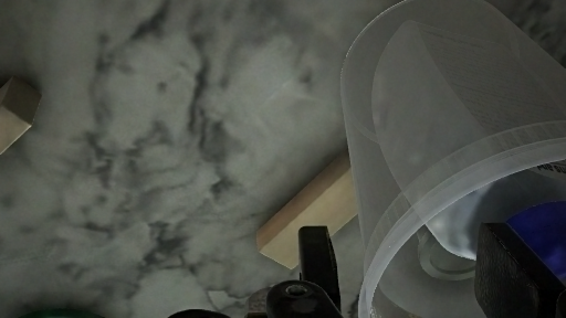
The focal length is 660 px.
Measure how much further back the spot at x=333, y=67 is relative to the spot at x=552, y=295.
17.7 cm.

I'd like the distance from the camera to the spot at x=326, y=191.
33.0 cm.

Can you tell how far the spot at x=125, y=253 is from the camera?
36.6 cm.

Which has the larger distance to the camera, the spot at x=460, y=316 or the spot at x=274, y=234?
The spot at x=274, y=234.

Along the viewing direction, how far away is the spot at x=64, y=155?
32.2 cm.

